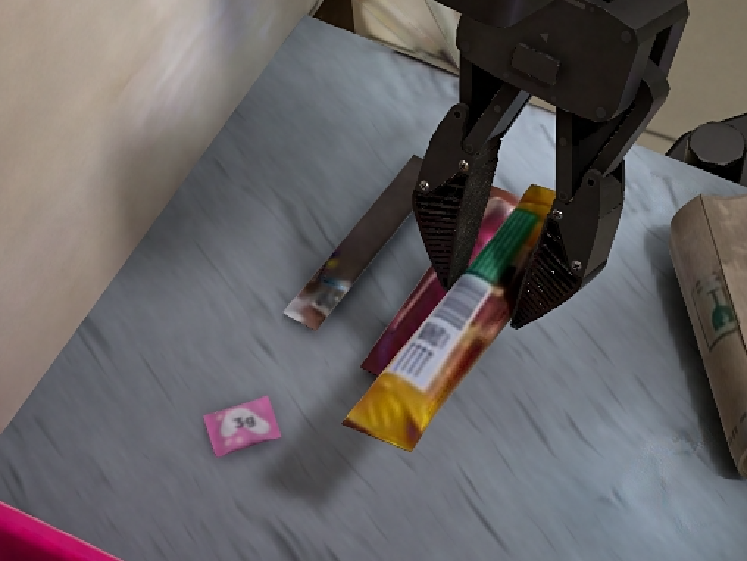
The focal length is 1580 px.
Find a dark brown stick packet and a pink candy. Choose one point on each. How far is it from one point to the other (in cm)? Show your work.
Dark brown stick packet: at (341, 268), depth ~ 86.3 cm
Pink candy: at (250, 430), depth ~ 81.2 cm
Offset in the image plane ~ 9.3 cm
Depth offset = 86.3 - 81.2 = 5.1 cm
Total distance = sqrt(offset in the image plane**2 + depth offset**2) = sqrt(9.3**2 + 5.1**2) = 10.6 cm
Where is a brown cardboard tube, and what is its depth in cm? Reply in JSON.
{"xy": [744, 345], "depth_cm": 77.7}
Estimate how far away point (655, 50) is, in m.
0.67
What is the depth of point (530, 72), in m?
0.66
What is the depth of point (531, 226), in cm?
76.0
